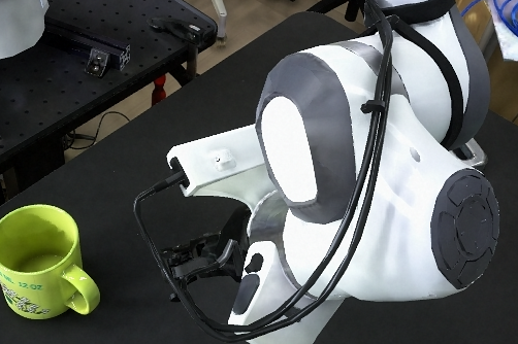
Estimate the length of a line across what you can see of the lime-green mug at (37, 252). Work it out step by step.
Physical span: about 12.4 cm
Opposite edges: (22, 207), (58, 314)
Span in the image = sqrt((58 - 22)^2 + (314 - 207)^2) = 113 px
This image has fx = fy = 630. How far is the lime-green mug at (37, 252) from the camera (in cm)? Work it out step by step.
Distance from the camera = focal length * physical span / span in the image = 630 * 12.4 / 113 = 69.1 cm
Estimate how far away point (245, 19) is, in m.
2.36
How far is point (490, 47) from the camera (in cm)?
151.3
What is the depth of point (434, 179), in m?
0.36
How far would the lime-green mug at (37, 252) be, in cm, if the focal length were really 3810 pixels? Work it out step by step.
Distance from the camera = focal length * physical span / span in the image = 3810 * 12.4 / 113 = 418.1 cm
